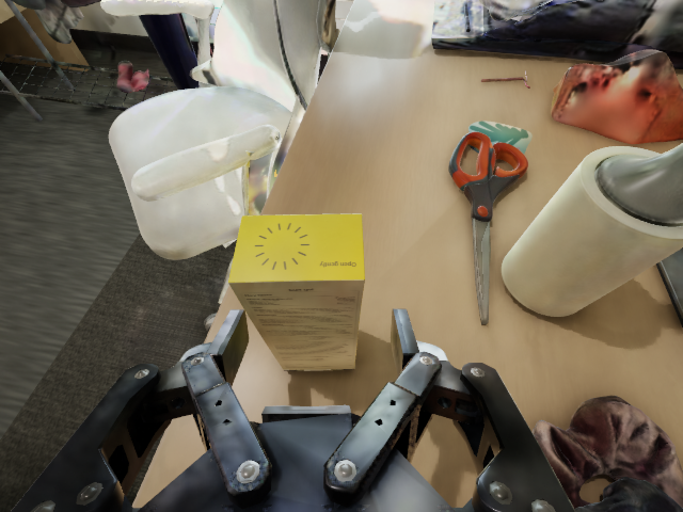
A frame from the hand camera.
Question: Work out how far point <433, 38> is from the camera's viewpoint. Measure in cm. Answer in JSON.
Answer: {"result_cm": 45.0}

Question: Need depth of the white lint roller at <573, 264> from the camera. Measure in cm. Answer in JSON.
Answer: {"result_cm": 19.3}

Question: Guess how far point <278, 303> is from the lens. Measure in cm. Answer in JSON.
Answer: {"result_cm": 13.3}

